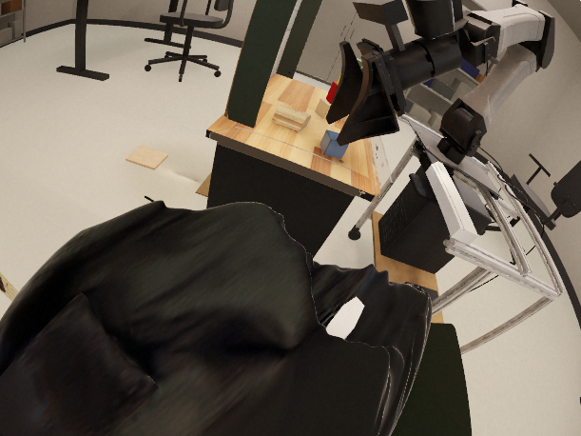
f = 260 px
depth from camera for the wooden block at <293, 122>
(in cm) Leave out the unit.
38.1

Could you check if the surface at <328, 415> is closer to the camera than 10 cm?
No

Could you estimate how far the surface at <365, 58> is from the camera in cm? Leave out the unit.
22.6

